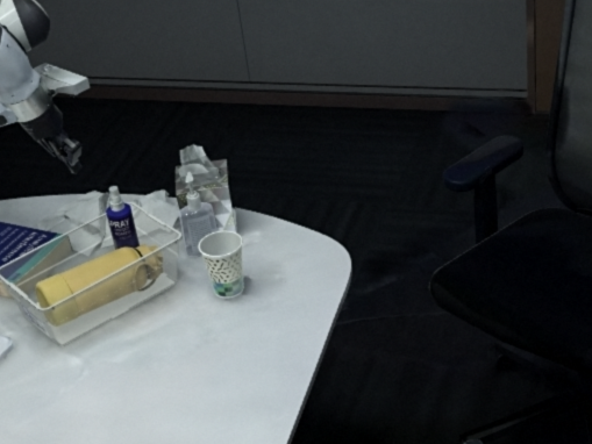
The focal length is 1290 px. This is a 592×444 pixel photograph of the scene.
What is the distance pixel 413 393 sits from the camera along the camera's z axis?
10.972ft

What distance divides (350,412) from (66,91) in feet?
4.18

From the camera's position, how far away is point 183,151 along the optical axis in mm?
2706

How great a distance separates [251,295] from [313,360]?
25.1cm

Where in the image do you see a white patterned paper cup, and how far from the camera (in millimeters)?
[226,256], 2502 millimeters

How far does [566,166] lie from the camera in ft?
9.71

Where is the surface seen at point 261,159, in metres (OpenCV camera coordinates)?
(-0.119, -0.211, 4.431)

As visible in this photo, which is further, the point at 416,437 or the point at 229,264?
the point at 416,437

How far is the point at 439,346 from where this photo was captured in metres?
3.49

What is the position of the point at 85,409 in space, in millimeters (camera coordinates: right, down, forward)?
(-382, 341, 2340)

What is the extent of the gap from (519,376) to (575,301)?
0.67 meters

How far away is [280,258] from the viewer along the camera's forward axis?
2.67 m

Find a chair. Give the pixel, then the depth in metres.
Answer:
(557,291), 2.768 metres

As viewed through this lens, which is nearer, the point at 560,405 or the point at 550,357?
the point at 550,357

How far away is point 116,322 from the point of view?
2549 mm

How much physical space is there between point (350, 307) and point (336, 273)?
1097mm

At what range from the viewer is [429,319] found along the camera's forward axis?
359.5cm

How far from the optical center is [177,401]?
232.8cm
